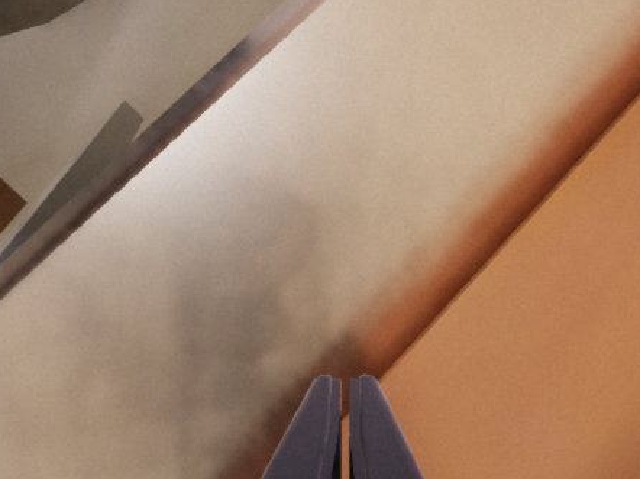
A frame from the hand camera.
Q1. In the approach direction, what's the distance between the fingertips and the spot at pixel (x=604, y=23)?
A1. 39 mm

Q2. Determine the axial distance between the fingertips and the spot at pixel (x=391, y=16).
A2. 34 mm

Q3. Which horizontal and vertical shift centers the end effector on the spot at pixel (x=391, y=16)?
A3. 6 mm to the right, then 45 mm up

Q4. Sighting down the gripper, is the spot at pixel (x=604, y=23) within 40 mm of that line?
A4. nope

